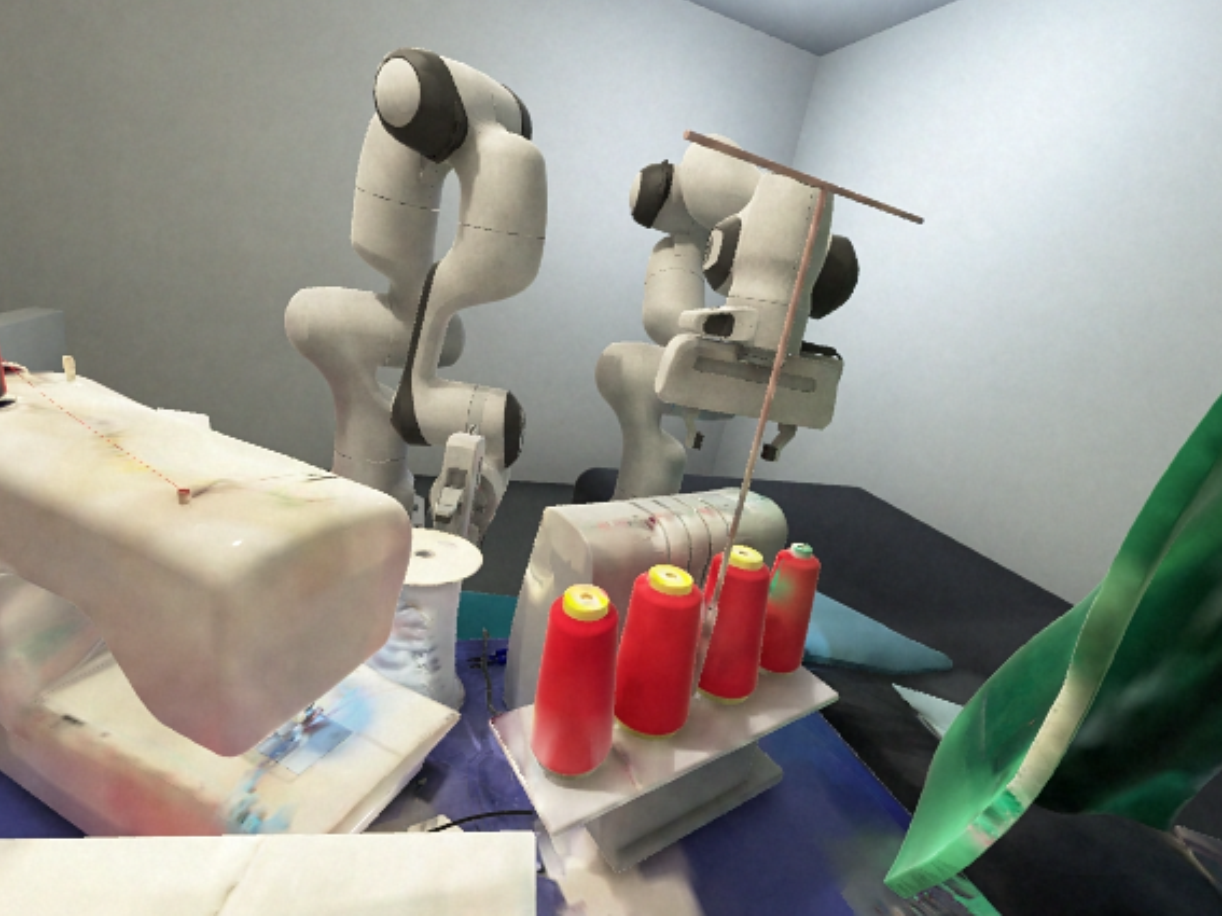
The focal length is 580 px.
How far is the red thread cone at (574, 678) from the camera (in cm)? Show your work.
True size: about 13.1 cm
Edge pixels: (569, 780), (579, 584)
Size in the image = sqrt((579 - 569)^2 + (780 - 584)^2) = 196 px
Depth = focal length * true size / size in the image = 580 * 13.1 / 196 = 38.8 cm
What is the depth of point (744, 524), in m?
0.609
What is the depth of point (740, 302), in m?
0.600
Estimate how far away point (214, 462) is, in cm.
40.2
